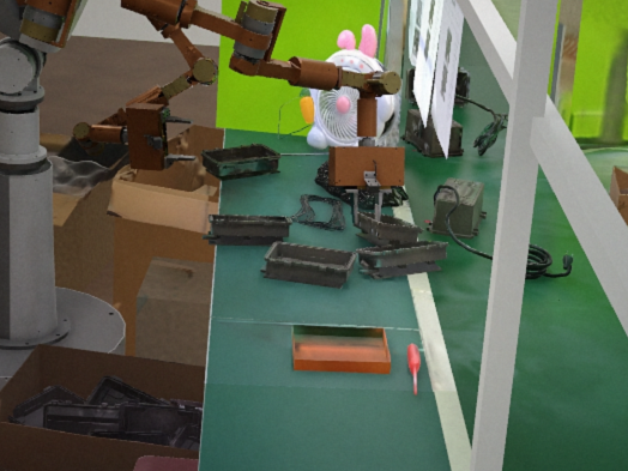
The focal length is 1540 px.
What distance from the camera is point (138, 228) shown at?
4.146m

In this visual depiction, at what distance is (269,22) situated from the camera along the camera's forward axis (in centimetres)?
298.7

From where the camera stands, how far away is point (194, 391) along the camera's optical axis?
3.373m

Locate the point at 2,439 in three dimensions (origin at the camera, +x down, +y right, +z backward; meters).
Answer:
(0.405, -0.619, -3.064)

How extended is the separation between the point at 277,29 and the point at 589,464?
3.526ft

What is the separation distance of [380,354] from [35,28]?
0.930 meters

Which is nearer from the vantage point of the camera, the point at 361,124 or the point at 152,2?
the point at 152,2

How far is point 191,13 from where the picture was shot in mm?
2990

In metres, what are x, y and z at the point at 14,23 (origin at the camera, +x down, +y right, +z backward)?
(-0.461, -0.650, -3.347)

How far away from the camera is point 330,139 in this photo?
12.691 ft

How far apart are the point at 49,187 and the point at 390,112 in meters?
0.839

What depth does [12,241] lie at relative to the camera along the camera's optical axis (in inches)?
141.13

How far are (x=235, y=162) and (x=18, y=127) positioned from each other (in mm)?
509

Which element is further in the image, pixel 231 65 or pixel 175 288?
pixel 175 288

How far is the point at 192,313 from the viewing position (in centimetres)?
381.8

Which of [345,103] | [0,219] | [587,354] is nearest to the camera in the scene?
[587,354]

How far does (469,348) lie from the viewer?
2.879m
